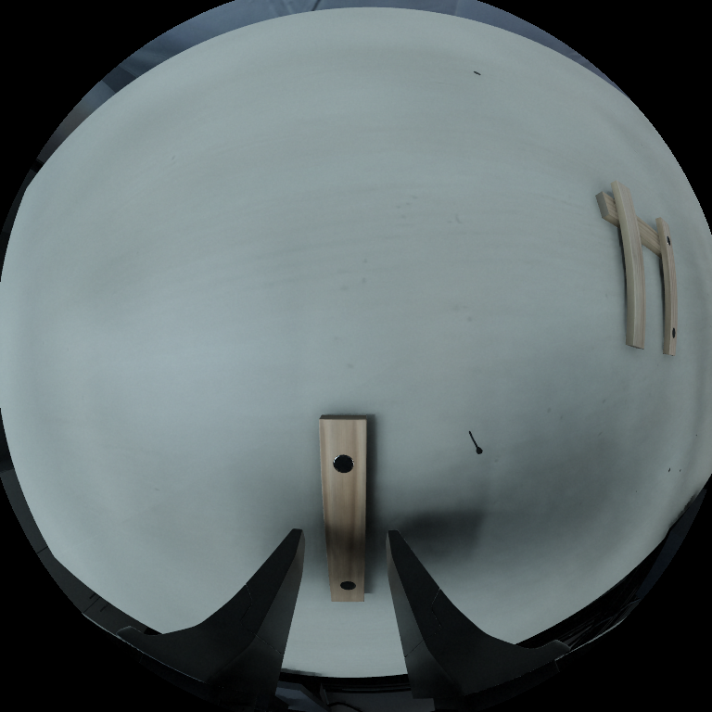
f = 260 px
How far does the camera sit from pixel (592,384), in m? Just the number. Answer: 0.097
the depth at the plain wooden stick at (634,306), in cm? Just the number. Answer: 8.6
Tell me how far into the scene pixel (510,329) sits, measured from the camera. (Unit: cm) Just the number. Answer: 9.7
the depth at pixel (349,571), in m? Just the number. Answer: 0.094
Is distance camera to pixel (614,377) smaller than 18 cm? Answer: yep
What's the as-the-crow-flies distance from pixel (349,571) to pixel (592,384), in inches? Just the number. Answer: 6.2
